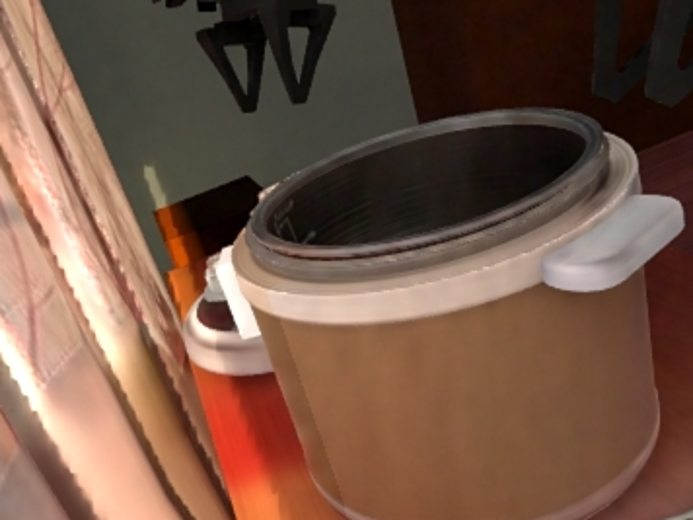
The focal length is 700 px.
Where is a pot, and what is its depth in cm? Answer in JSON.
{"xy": [401, 182], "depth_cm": 59.8}
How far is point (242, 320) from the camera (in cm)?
51.6
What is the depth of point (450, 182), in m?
0.59
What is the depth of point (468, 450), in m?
0.42
